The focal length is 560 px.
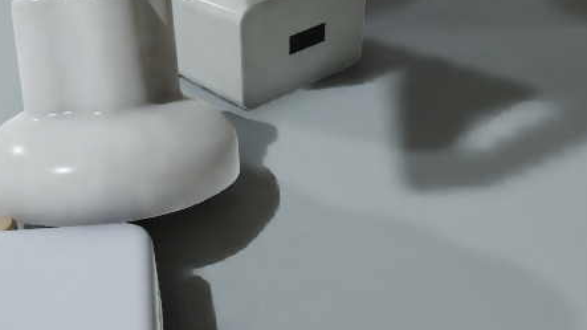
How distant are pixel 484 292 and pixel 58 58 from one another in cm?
7.6

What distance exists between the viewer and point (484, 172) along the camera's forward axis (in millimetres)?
124

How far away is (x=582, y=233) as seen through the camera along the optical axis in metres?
0.11

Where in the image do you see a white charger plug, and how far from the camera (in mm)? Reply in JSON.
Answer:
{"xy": [290, 44], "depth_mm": 142}

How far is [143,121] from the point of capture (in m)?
0.09

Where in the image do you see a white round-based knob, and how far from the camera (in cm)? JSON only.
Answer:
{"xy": [100, 146], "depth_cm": 8.1}

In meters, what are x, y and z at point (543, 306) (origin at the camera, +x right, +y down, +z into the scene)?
(0.034, 0.020, 0.097)

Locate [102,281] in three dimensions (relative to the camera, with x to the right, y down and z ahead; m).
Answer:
(-0.025, 0.015, 0.071)

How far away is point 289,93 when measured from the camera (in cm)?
15.1

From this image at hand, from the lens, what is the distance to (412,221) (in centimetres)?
11.1

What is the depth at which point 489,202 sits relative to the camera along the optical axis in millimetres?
117

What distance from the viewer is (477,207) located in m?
0.12

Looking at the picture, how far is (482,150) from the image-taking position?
5.16 inches
